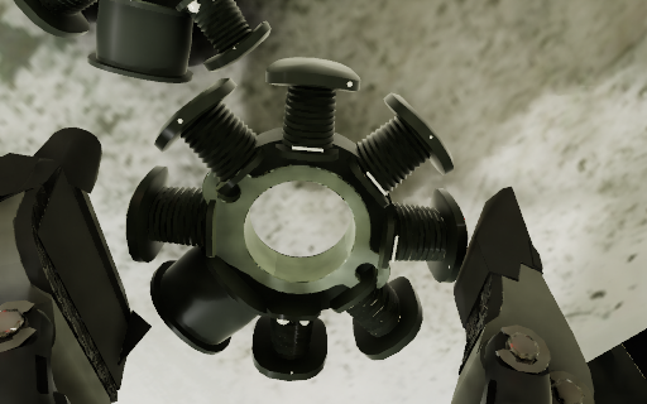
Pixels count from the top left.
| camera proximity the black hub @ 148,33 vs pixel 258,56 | the black hub @ 148,33 |
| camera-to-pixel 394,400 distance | 222mm |
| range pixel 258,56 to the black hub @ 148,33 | 39mm |
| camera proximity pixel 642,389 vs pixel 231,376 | pixel 231,376 |
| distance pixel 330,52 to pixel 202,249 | 80mm |
